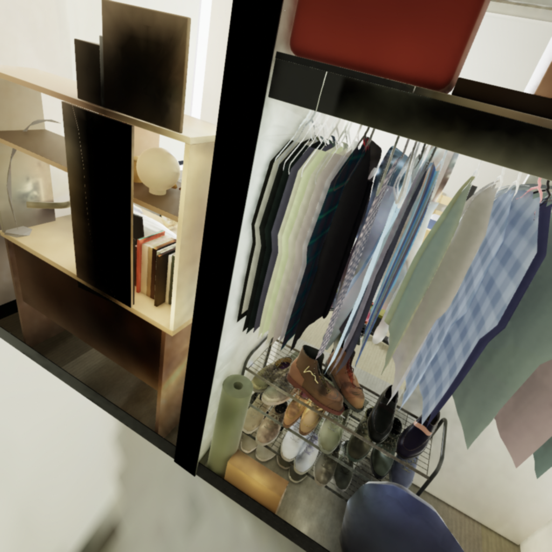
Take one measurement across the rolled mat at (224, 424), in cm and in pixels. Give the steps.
True size ≈ 12.2 cm
Edge pixels: (215, 422), (242, 429)
Apparent size = √((242 − 215)² + (429 − 422)²) = 28 px
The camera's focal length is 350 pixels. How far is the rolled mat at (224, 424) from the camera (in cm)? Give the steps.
Depth = focal length × true size ÷ apparent size = 350 × 12.2 ÷ 28 = 152.5 cm
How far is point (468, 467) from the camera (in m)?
1.705
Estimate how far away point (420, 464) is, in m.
1.837
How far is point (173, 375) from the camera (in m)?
1.635
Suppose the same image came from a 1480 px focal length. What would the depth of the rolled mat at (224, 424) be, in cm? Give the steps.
Depth = focal length × true size ÷ apparent size = 1480 × 12.2 ÷ 28 = 644.9 cm
